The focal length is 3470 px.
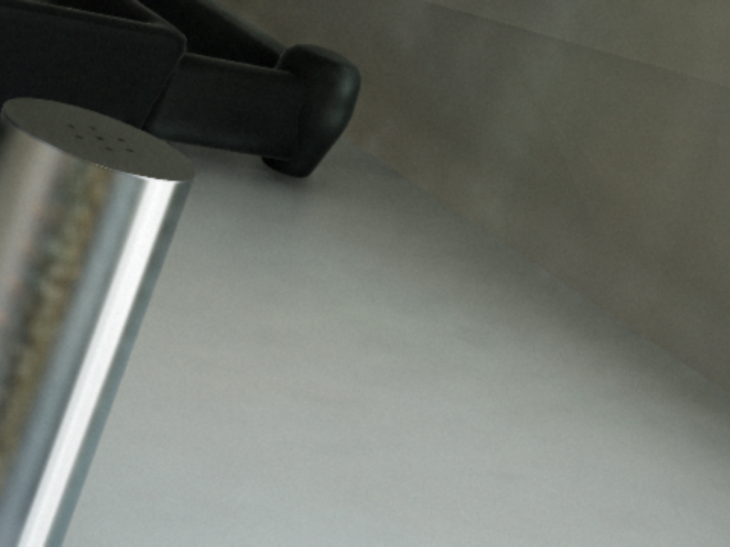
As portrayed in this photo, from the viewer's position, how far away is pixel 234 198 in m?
0.871

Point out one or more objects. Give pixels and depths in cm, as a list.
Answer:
- canister (9, 476): 54.2 cm

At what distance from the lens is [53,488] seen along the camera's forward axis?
546 millimetres

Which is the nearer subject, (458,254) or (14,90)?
(14,90)

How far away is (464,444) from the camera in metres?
0.744

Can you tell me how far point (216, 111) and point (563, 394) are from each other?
0.131 metres

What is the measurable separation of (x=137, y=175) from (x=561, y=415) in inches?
10.94

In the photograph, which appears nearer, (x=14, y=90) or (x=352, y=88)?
(x=14, y=90)

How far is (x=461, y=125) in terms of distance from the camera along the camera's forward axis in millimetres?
946

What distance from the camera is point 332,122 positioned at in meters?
0.902

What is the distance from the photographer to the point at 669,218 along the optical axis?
2.906 feet

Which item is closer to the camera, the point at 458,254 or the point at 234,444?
the point at 234,444

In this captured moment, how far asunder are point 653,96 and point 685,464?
13.7 cm

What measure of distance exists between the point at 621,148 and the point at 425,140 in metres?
0.075

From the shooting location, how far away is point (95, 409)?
545 millimetres

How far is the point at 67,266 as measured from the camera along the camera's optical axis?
53.2 cm

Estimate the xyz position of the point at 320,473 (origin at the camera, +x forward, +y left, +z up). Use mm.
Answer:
(690, 9, -40)

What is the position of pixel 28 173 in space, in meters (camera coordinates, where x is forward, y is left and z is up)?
(0.531, 0.051, 0.015)
